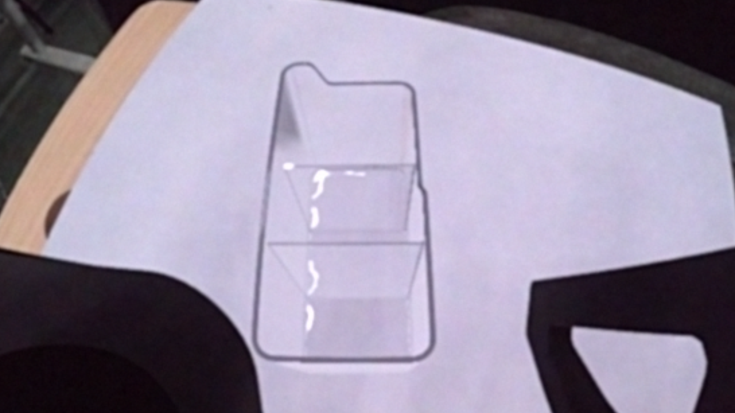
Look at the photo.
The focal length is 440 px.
The point at [81, 225] lies roughly 10 in from the fingertips.
The point at [209, 189] lies roughly 8 in from the fingertips.
